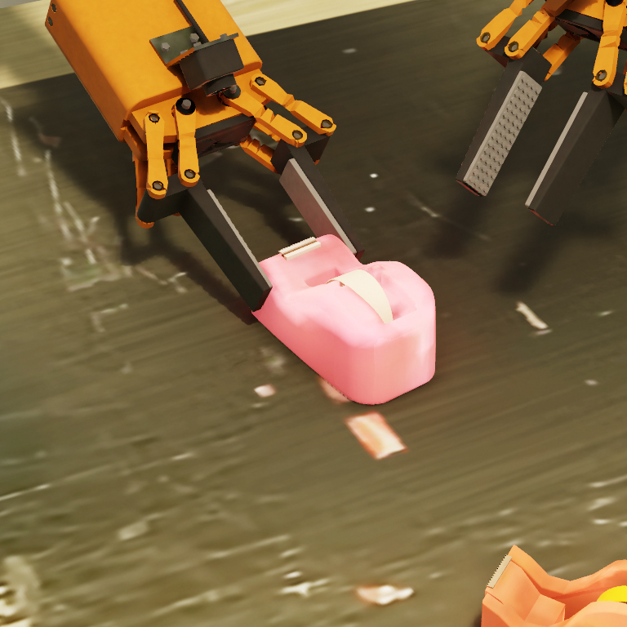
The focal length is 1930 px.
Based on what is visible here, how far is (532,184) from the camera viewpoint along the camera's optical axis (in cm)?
109.5

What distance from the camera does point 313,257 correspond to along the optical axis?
0.973 meters

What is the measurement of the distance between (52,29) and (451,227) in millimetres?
240

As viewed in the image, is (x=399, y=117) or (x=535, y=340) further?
(x=399, y=117)

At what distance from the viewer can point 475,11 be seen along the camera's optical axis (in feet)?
4.143

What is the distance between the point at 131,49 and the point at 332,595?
1.064 feet

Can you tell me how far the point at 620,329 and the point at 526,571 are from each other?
0.217 meters

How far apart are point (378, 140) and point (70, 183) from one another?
18.3 centimetres

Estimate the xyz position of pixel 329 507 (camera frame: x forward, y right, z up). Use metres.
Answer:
(0.875, 0.007, -0.088)

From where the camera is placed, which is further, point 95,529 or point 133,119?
point 133,119

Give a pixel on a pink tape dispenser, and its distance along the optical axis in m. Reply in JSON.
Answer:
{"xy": [318, 312], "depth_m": 0.932}

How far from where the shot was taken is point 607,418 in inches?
36.58

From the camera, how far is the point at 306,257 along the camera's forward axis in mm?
972

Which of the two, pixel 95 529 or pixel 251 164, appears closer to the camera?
pixel 95 529

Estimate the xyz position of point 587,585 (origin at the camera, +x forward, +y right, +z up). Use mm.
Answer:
(795, 113, -112)

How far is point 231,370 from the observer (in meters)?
0.955

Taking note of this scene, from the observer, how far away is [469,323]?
0.989 metres

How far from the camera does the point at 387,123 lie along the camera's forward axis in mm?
1147
